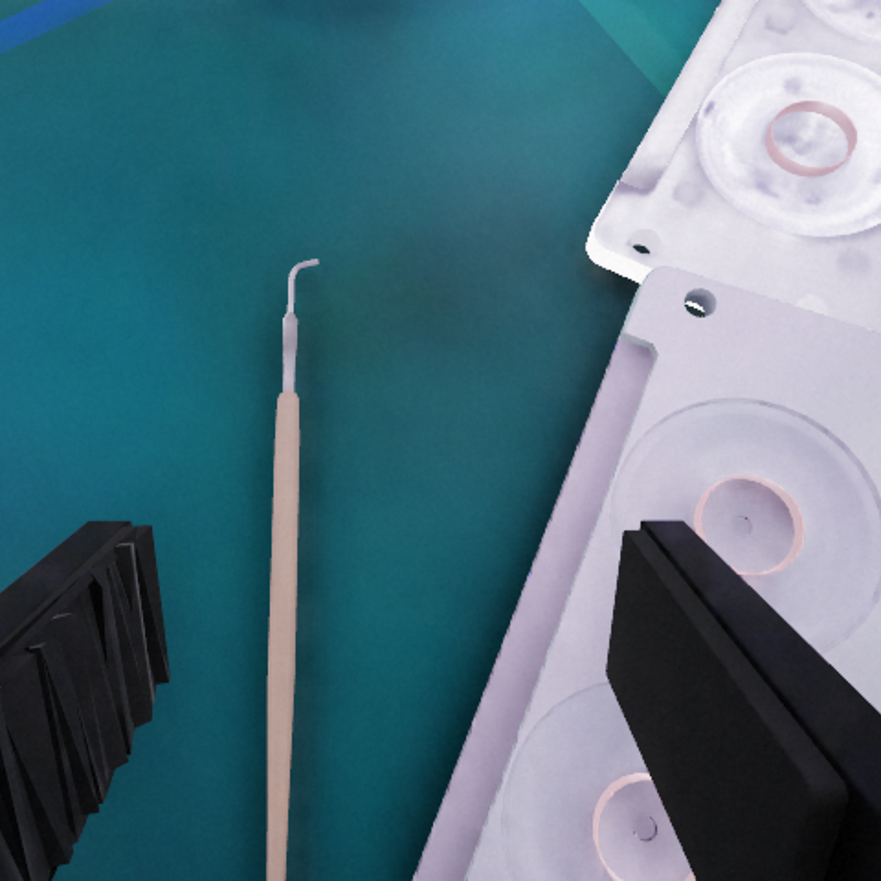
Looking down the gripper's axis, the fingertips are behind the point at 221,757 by 20 millimeters.
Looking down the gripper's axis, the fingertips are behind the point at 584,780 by 8 millimeters.
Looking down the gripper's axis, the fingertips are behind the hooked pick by 15 millimeters.
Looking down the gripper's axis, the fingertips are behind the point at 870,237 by 68 millimeters.
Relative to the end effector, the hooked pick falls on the left.
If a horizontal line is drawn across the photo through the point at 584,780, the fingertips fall above it.
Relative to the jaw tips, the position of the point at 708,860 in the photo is lower.
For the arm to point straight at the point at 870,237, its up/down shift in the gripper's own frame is 55 millimeters up.
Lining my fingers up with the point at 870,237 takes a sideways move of 113 millimeters to the right.
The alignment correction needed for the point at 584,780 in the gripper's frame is 38 millimeters to the right and 45 millimeters down.
